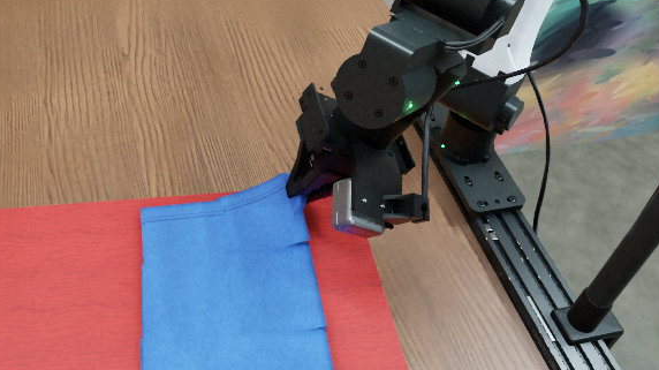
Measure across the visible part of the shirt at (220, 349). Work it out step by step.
True size ≈ 16.0 cm
Endpoints: (140, 353), (328, 344)
Apparent size = sqrt((328 - 140)^2 + (353 - 344)^2) = 188 px
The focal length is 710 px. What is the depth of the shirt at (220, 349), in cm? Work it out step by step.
Distance from the camera = focal length * true size / apparent size = 710 * 16.0 / 188 = 60.4 cm
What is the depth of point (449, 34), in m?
0.55
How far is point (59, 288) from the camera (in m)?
0.65
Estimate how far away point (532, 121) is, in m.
1.86
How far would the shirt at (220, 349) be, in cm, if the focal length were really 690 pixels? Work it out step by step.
Distance from the camera = focal length * true size / apparent size = 690 * 16.0 / 188 = 58.7 cm
